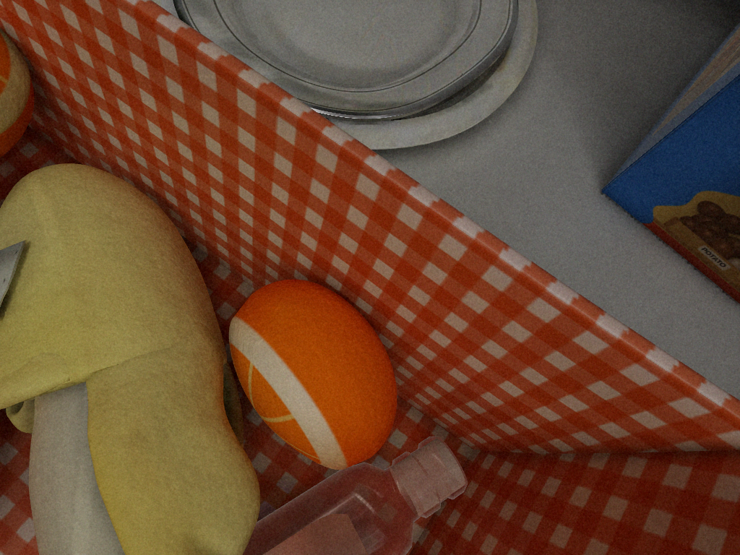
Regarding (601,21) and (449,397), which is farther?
(601,21)

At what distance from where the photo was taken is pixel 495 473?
14.8 cm

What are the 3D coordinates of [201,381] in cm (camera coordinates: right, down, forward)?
(-4.1, 2.5, 11.5)

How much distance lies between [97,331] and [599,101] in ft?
0.78

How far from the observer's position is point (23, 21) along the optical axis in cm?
12.9

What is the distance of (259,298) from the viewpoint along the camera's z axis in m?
0.12

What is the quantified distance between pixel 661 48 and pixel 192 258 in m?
0.26

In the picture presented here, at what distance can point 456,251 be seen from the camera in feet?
0.31

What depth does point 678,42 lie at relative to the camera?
0.845 ft

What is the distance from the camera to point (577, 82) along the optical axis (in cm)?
23.8

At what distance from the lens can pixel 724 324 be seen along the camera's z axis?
0.20 metres

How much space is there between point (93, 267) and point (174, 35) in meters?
0.06

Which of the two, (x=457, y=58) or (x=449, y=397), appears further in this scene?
(x=457, y=58)

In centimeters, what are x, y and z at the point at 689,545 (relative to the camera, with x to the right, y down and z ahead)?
(5.8, 4.9, 8.7)

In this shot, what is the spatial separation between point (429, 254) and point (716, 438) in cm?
6.6

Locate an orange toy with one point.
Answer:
(290, 330)

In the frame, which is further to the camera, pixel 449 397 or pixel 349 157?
pixel 449 397

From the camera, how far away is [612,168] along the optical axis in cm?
22.3
